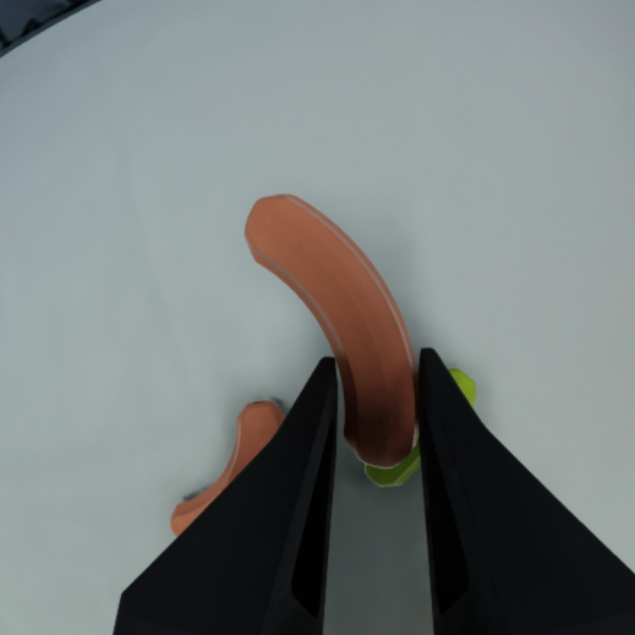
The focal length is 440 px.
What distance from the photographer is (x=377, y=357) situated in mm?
100

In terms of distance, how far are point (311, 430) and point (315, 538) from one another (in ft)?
0.11

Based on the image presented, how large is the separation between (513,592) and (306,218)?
0.09m

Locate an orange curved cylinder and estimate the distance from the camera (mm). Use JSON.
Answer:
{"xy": [378, 384], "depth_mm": 101}

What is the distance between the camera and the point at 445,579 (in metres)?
0.08

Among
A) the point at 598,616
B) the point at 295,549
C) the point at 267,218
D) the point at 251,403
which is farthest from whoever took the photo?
the point at 251,403

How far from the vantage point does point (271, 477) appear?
0.07 metres

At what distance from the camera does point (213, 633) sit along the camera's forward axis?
0.04 metres

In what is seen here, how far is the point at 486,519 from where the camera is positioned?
0.172ft

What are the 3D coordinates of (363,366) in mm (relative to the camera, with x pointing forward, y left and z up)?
(102, -11, -11)

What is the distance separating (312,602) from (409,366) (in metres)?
0.06

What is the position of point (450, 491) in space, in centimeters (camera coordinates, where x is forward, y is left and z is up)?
(6.7, -2.1, -3.0)

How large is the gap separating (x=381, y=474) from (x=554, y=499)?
10.9 centimetres

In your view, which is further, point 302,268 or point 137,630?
point 302,268

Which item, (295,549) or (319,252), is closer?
(295,549)

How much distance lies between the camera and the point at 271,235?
0.329ft

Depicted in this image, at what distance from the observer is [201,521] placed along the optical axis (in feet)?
0.19

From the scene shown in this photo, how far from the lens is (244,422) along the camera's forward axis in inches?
6.25
